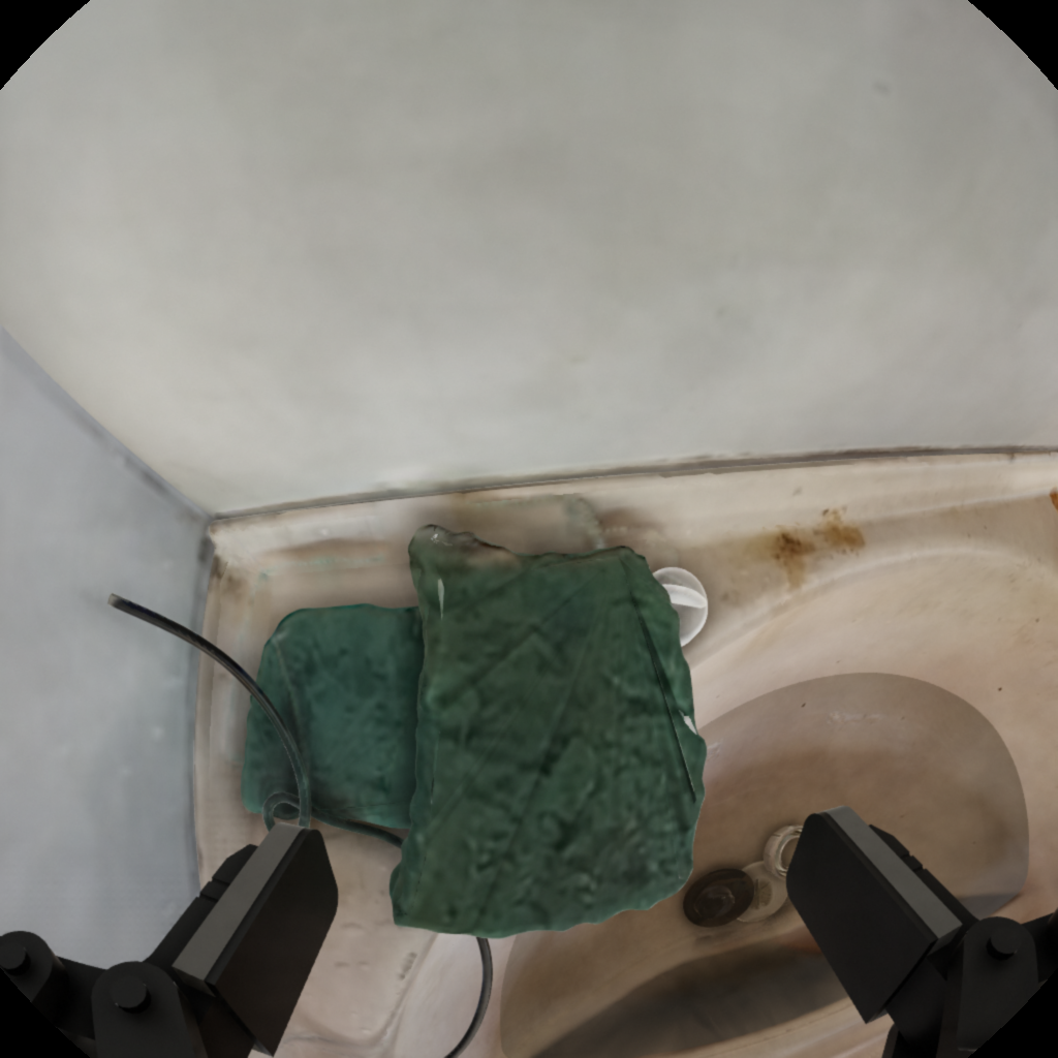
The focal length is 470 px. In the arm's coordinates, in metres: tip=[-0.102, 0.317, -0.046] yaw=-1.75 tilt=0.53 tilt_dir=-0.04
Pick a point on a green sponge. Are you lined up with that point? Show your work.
Green sponge: at (531, 683)
Spot straight below the gripper: (569, 830)
Gap right in the picture ≈ -0.009 m
Gap up in the picture ≈ 0.037 m
Picture right, in the arm's axes = (cos(yaw), sin(yaw)) = (cos(-1.75), sin(-1.75)) = (-0.178, -0.984)
Picture up, in the arm's axes = (-sin(yaw), cos(yaw)) = (0.984, -0.178)
Move = gap right × picture right + gap up × picture up = -0.009 × (-0.178, -0.984) + 0.037 × (0.984, -0.178) = (0.038, 0.002) m
Target = tip + move = (-0.102, 0.317) + (0.038, 0.002) = (-0.064, 0.319) m
Distance to move = √(0.038² + 0.002²) = 0.038 m
Lined up (within 0.02 m)? 0.038 ≥ 0.02, so no
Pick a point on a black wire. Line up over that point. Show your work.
Black wire: at (222, 657)
Spot straight below the gripper: (569, 830)
Gap right in the picture ≈ -0.088 m
Gap up in the picture ≈ 0.037 m
Picture right, in the arm's axes = (cos(yaw), sin(yaw)) = (cos(-1.75), sin(-1.75)) = (-0.178, -0.984)
Picture up, in the arm's axes = (-sin(yaw), cos(yaw)) = (0.984, -0.178)
Move = gap right × picture right + gap up × picture up = -0.088 × (-0.178, -0.984) + 0.037 × (0.984, -0.178) = (0.052, 0.080) m
Target = tip + move = (-0.102, 0.317) + (0.052, 0.080) = (-0.050, 0.397) m
Distance to move = √(0.052² + 0.080²) = 0.095 m
Lined up already (within 0.02 m)? 0.095 ≥ 0.02, so no
